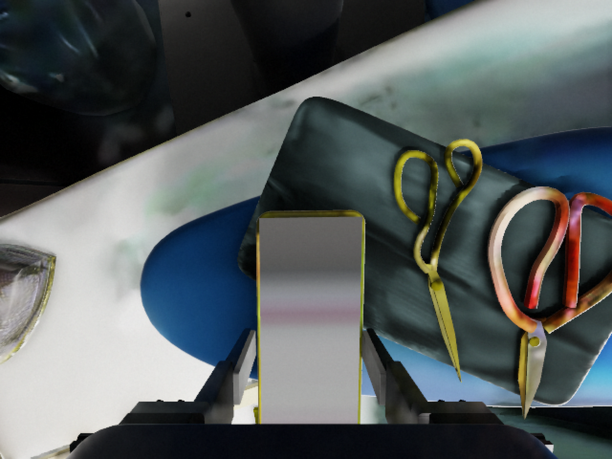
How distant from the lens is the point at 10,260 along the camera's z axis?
34.3 centimetres

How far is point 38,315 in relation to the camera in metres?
0.370

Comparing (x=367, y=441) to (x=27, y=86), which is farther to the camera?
(x=27, y=86)

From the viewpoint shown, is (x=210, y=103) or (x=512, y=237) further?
(x=210, y=103)

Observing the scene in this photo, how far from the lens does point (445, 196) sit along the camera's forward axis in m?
0.219

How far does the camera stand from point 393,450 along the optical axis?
0.084 metres

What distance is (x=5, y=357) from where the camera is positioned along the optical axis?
0.374 meters

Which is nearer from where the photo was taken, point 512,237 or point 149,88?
point 512,237

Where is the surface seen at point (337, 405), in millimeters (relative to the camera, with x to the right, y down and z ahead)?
(20, 115, 193)

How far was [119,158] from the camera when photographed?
110.1cm

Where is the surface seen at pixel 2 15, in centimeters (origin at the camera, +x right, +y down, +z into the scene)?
(-73.1, -51.5, 71.3)

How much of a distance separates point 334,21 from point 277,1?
0.405 ft

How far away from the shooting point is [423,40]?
1.107 feet

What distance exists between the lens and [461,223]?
8.68 inches

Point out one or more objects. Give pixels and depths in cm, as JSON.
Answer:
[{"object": "red handled scissors", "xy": [574, 309], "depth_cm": 21.6}, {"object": "yellow scissors", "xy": [447, 331], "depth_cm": 22.6}]

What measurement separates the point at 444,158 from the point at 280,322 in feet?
0.531

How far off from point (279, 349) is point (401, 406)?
0.286 ft

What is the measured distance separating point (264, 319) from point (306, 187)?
0.099 m
